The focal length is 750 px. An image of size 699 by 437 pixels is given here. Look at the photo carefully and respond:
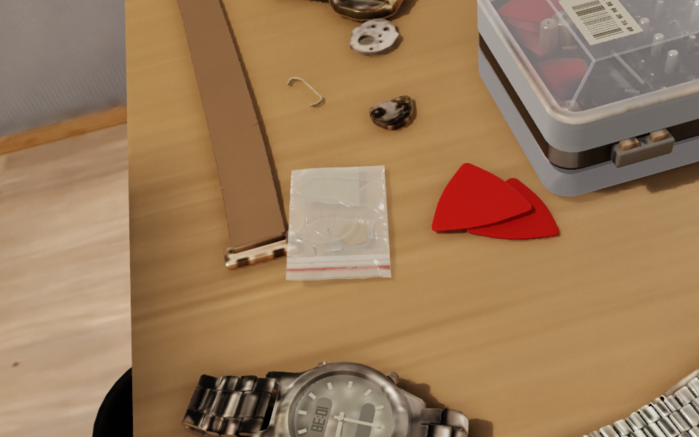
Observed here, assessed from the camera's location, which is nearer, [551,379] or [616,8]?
[551,379]

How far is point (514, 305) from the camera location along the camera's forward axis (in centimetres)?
27.2

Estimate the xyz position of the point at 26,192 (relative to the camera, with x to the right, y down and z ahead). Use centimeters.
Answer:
(-69.6, -5.7, 161.6)

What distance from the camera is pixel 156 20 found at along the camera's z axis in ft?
1.406

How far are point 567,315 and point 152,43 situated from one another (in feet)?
0.888

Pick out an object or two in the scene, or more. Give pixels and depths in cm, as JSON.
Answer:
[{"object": "silver digital watch", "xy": [369, 434], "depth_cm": 22.6}, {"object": "red pick", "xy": [484, 195], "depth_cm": 30.3}, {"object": "small metallic component", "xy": [379, 113], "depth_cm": 34.5}, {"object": "small clear zip bag", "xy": [337, 206], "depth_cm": 30.8}]

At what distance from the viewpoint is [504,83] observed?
314mm

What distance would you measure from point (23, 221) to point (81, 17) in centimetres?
43.4

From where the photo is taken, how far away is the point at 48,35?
1538mm

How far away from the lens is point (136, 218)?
0.329m

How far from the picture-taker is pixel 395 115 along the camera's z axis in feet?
1.119

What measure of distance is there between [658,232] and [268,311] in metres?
0.150

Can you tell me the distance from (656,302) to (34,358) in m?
1.275

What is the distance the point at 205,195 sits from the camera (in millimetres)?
332

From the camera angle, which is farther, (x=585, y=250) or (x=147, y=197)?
(x=147, y=197)

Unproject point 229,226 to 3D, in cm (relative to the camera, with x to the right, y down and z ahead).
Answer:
(-5.0, 0.3, 31.4)

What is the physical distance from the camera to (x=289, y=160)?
338 millimetres

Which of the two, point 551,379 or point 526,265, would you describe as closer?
point 551,379
